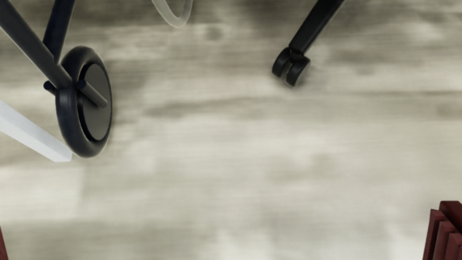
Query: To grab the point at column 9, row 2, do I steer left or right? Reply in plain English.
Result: To reach the point at column 9, row 2, the hand has to go left.
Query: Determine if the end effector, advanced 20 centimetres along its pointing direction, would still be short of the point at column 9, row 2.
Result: Yes
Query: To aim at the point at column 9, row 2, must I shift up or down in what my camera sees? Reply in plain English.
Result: To aim directly at the point at column 9, row 2, the end effector must shift, in its own camera frame, up.
